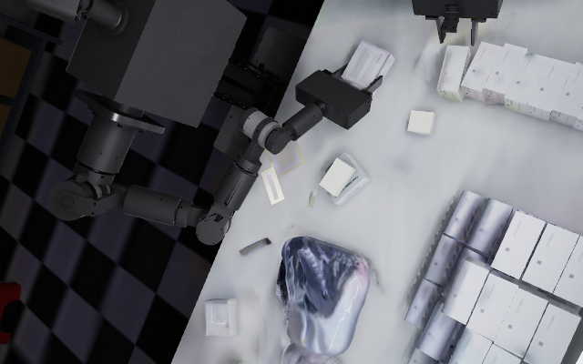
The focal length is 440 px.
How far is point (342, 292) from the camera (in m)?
0.993
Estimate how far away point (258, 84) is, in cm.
162.7
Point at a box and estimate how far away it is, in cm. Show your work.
Location: (361, 71)
Edge pixels: (357, 87), (379, 48)
Size in the image = sqrt((379 - 357)^2 + (87 - 48)^2) = 45 px
Actual size: about 10.2 cm
Depth = focal length * actual size / size in the image = 440 * 10.2 / 45 = 99.7 cm
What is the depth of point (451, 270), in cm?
88.2
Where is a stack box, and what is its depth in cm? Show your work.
Location: (463, 211)
Edge pixels: (454, 237), (474, 193)
Size in the image = sqrt((474 - 454)^2 + (237 - 193)^2) = 48 px
Actual size: about 9.8 cm
Depth = focal length * actual size / size in the image = 440 * 9.8 / 48 = 89.8 cm
